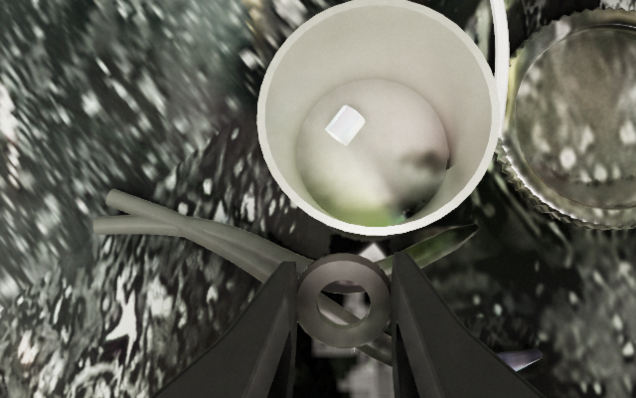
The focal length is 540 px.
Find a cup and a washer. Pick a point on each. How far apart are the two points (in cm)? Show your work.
Cup: at (364, 65), depth ≈ 17.7 cm
Washer: at (346, 262), depth ≈ 11.7 cm
Gap in the image plane ≈ 5.8 cm
Depth gap = 17.7 - 11.7 = 6.0 cm
Total distance = sqrt(gap in the image plane^2 + depth gap^2) = sqrt(5.8^2 + 6.0^2) = 8.3 cm
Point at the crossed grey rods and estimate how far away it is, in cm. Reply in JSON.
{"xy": [141, 217], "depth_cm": 18.9}
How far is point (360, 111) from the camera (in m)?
0.190
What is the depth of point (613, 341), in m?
0.179
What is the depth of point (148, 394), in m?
0.189
